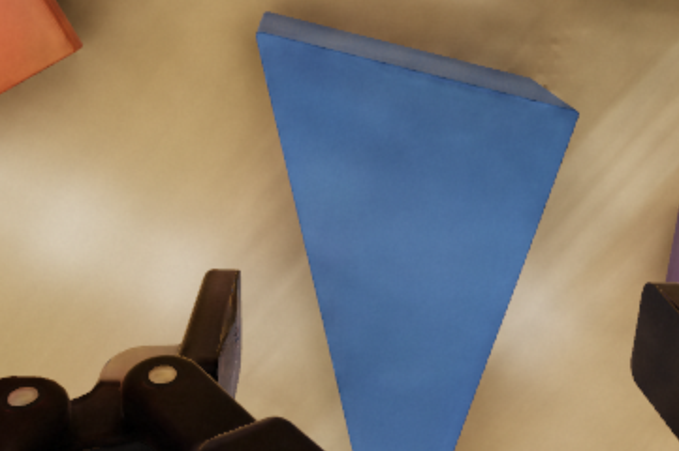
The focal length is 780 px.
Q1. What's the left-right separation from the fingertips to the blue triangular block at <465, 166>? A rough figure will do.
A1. Right 0.01 m

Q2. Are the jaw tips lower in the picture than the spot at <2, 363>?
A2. No

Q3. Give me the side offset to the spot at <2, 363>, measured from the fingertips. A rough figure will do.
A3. Left 0.12 m

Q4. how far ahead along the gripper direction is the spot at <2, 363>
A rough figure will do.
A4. 0.05 m

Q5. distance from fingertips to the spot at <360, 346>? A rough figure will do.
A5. 0.03 m

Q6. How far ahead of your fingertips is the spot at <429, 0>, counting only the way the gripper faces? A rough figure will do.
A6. 0.05 m

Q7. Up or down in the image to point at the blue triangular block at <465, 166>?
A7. Up

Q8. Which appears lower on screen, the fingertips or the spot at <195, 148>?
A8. The fingertips

